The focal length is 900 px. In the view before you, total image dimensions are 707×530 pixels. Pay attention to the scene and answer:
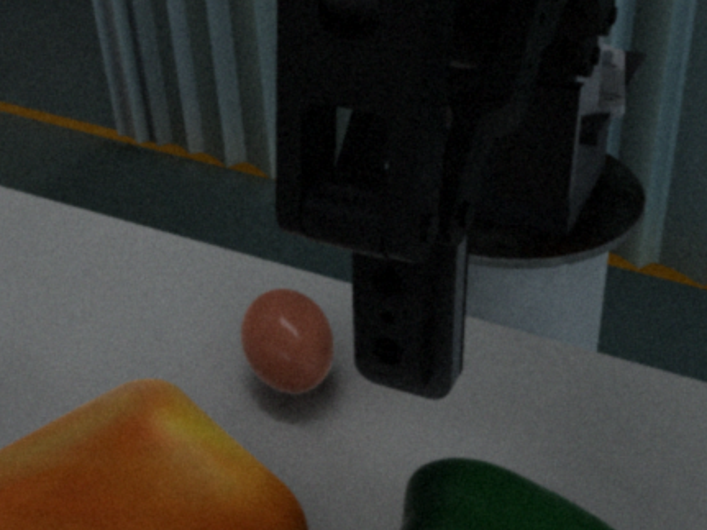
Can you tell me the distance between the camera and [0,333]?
490 millimetres

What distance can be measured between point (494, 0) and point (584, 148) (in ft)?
1.94

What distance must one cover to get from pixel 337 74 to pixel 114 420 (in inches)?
9.55

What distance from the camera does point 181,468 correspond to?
12.70 inches

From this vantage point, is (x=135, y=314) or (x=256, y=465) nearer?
(x=256, y=465)

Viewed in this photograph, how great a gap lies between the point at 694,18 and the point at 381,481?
63.84 inches

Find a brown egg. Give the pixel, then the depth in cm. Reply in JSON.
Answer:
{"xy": [287, 340], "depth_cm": 41.1}

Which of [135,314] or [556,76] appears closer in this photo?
[556,76]

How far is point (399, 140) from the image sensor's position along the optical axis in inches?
5.29

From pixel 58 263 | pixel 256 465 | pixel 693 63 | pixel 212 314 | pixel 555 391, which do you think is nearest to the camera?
pixel 256 465

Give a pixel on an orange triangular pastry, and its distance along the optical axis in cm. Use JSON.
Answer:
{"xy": [158, 470], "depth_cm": 32.3}

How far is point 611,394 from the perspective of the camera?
1.385ft

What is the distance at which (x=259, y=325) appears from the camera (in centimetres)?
42.0

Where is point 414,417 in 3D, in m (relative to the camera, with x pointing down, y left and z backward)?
(0.070, -0.028, -0.417)

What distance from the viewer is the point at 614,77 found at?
77.2cm

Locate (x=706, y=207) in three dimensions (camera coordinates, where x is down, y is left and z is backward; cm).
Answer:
(-12.3, -75.5, -188.1)

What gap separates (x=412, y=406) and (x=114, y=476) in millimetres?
150

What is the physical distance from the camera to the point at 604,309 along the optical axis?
6.287ft

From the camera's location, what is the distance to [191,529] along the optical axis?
0.31 m
